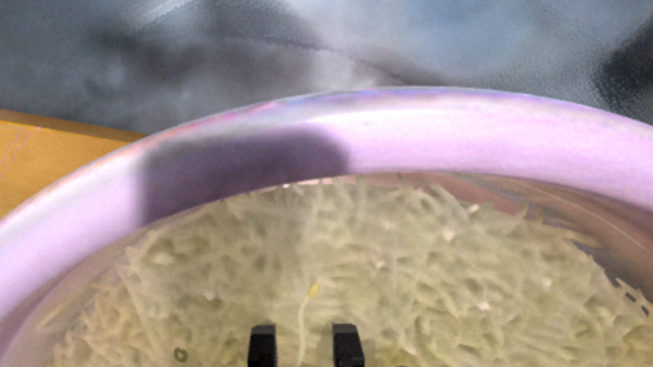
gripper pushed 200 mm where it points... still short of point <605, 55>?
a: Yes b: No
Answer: b: No
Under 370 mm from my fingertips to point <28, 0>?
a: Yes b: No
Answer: a: Yes
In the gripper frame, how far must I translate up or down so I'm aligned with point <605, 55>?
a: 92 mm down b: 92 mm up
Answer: b: 92 mm up
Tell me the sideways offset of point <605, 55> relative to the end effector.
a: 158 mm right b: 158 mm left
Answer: a: 158 mm right
